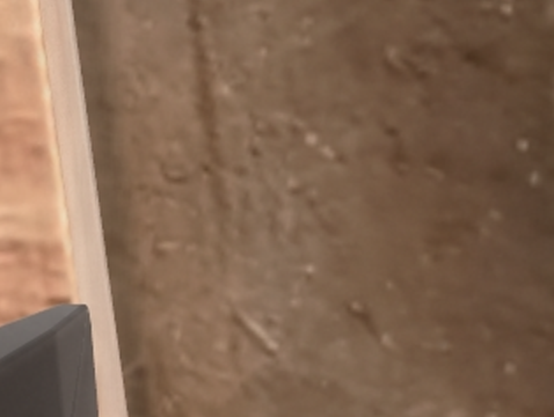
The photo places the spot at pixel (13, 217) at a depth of 234 millimeters.
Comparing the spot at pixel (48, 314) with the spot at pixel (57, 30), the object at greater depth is the spot at pixel (57, 30).
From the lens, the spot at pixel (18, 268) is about 234 millimeters away.
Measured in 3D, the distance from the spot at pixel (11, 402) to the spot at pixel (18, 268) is 148 millimeters.
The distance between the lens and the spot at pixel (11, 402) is 89 millimeters.
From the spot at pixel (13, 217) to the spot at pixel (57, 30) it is 52 millimeters.
